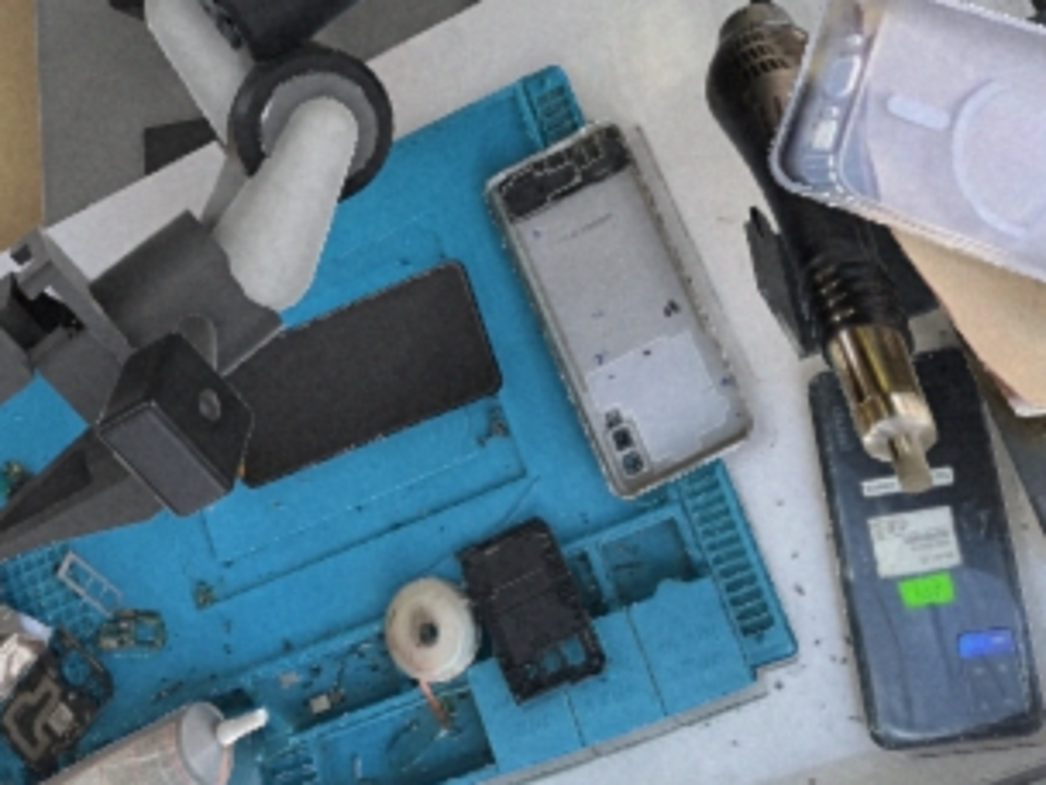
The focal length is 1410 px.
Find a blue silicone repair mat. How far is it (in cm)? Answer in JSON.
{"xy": [332, 755], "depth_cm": 69.2}
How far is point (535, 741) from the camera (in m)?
0.656
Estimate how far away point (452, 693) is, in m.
0.677
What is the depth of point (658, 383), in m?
0.657
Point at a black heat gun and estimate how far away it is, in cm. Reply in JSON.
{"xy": [748, 80], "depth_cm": 56.0}
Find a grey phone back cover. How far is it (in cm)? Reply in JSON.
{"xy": [621, 253], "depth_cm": 66.9}
